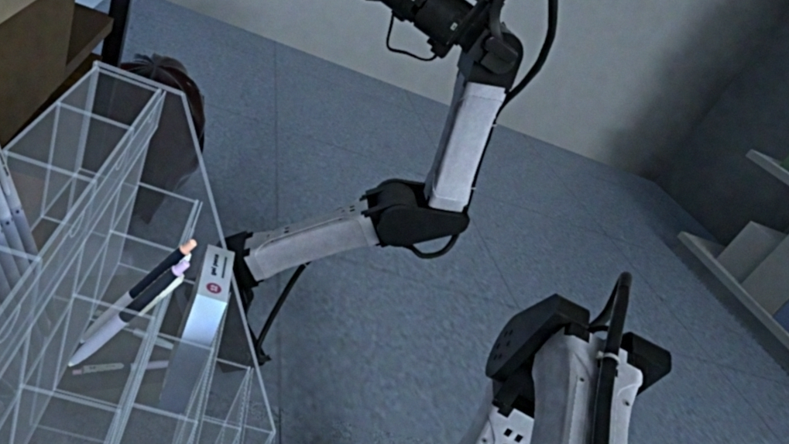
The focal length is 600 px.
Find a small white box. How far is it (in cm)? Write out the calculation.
Location: (199, 321)
Endpoints: (193, 342), (225, 249)
Size in the image = √((225 − 193)² + (342 − 249)²) = 98 px
Physical size ≈ 9.4 cm
Distance = focal length × physical size ÷ size in the image = 600 × 9.4 ÷ 98 = 57.6 cm
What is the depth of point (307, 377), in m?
0.969
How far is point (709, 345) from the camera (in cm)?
163.8
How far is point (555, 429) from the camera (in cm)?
38.6
